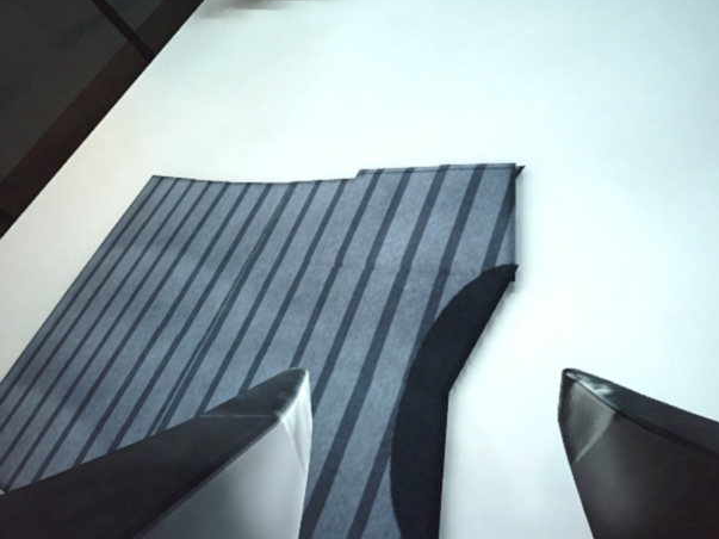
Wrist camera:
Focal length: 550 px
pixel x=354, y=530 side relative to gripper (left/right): left
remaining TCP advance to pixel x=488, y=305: 8 inches
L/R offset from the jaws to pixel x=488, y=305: right by 2 inches
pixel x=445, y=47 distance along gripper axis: 16 inches
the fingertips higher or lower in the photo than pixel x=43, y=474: higher
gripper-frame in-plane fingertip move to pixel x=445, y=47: right by 2 inches and up by 4 inches
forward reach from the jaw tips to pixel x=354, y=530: 6 inches
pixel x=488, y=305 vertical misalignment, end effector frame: down by 2 inches
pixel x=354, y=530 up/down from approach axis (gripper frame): down by 6 inches
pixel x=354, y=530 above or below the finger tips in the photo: below
